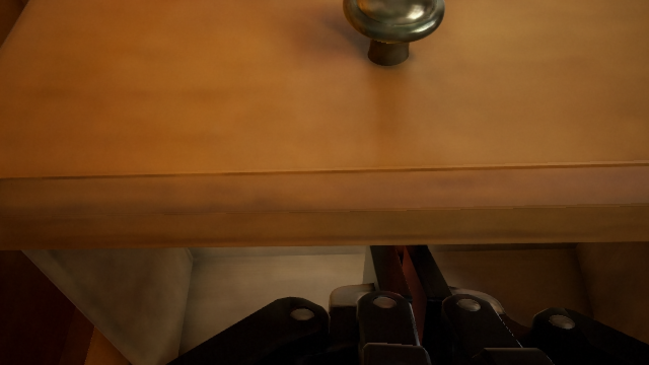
Question: What's the depth to the spot at pixel <226, 321>? Reply in plain English.
Answer: From where the picture was taken, the spot at pixel <226, 321> is about 247mm away.

Question: What's the depth to the spot at pixel <508, 31>? Reply in plain English.
Answer: From where the picture was taken, the spot at pixel <508, 31> is about 134mm away.

Question: What's the depth to the spot at pixel <49, 152>? Reply in plain English.
Answer: From where the picture was taken, the spot at pixel <49, 152> is about 120mm away.

Question: What's the depth to the spot at pixel <452, 165>? Reply in plain English.
Answer: From where the picture was taken, the spot at pixel <452, 165> is about 110mm away.

Question: What's the depth to the spot at pixel <352, 185>? Reply in plain English.
Answer: From where the picture was taken, the spot at pixel <352, 185> is about 111mm away.

Question: What's the depth to the spot at pixel <296, 253>? Reply in plain English.
Answer: From where the picture was taken, the spot at pixel <296, 253> is about 263mm away.

